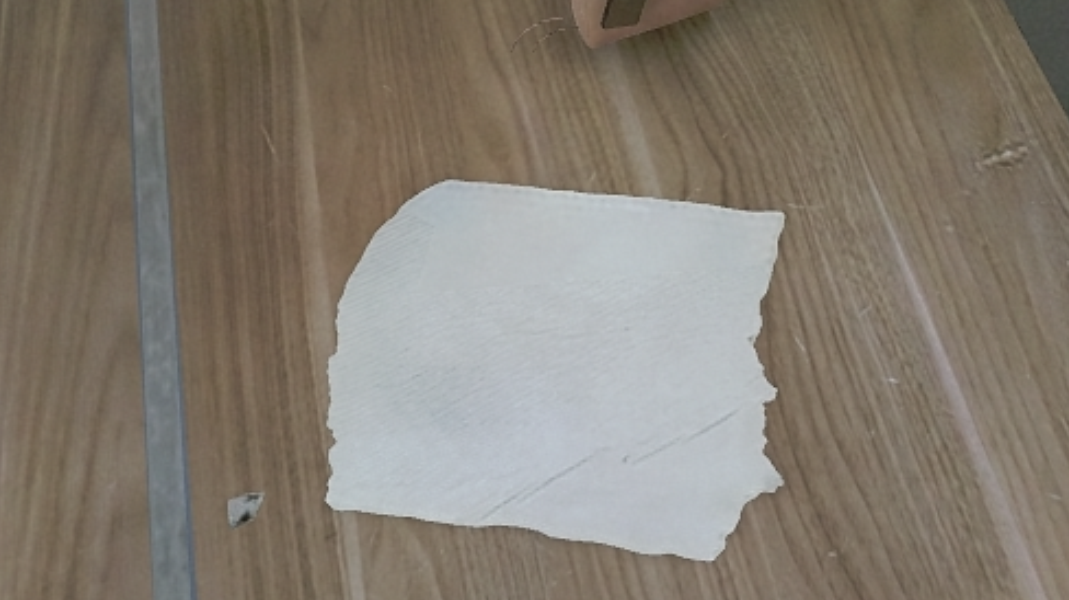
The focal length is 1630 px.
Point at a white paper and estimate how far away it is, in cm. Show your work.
Location: (564, 408)
Edges: (337, 338), (777, 391)
Size in pixels = sqrt((777 - 337)^2 + (391 - 338)^2) = 443 px
Real size ≈ 21.5 cm
Distance from the camera = focal length * real size / size in pixels = 1630 * 21.5 / 443 = 79.1 cm
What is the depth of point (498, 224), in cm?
83.3
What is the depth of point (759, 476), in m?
0.720
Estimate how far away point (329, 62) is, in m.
0.928
